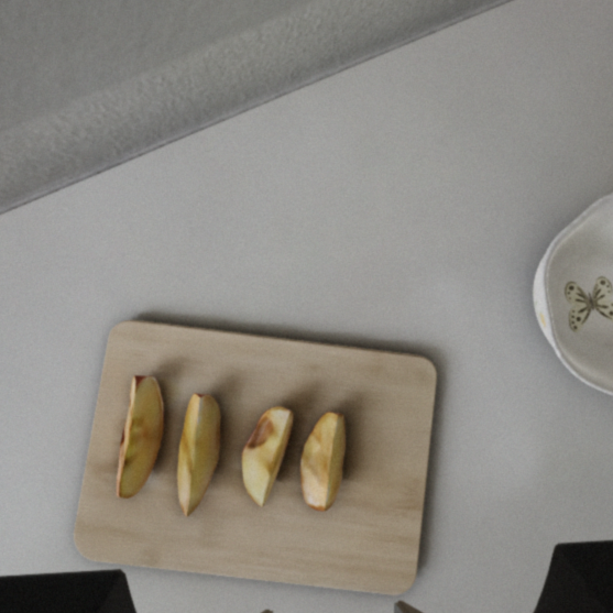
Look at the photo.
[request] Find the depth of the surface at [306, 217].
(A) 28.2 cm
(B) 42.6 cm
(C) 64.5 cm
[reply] (A)
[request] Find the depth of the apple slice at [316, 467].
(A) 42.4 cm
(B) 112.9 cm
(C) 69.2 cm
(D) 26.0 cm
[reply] (D)
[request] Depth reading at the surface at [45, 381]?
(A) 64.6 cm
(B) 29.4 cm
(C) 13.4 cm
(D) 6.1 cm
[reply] (B)
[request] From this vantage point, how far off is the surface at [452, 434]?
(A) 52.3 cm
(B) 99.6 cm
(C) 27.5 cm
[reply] (C)
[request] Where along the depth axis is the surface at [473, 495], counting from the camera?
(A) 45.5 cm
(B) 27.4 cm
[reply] (B)
